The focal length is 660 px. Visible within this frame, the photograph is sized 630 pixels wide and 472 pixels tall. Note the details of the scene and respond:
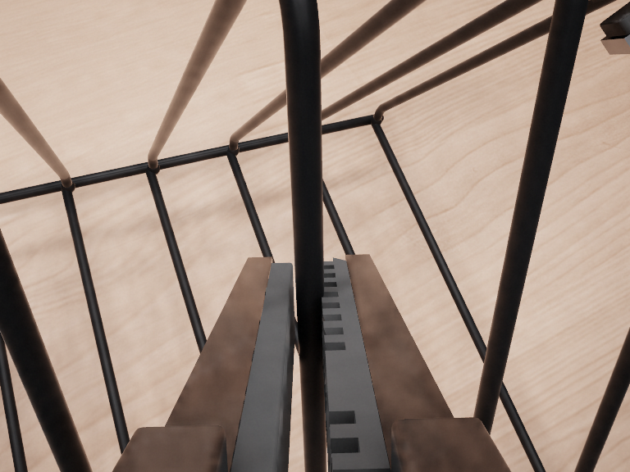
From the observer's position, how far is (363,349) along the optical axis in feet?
0.209

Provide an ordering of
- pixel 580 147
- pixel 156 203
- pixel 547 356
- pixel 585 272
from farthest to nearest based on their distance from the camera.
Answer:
pixel 580 147 → pixel 585 272 → pixel 547 356 → pixel 156 203

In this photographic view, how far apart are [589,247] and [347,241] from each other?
0.411ft

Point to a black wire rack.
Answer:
(307, 102)

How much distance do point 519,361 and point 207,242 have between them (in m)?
0.136

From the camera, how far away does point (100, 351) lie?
0.708ft

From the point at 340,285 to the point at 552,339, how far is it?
0.220 m

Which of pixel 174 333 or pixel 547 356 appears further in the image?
pixel 547 356

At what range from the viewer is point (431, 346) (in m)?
0.267

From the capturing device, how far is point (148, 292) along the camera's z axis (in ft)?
0.840

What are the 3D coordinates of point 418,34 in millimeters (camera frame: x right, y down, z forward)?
(54, -104, 343)

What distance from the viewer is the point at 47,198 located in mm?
266

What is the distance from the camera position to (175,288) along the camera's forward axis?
0.259 meters

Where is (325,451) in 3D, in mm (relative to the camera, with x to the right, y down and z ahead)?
(2, 32, 100)

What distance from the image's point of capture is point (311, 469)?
3.97 inches

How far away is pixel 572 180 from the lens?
0.318 meters

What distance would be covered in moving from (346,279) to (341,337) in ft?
0.064

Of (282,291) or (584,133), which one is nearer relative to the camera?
(282,291)
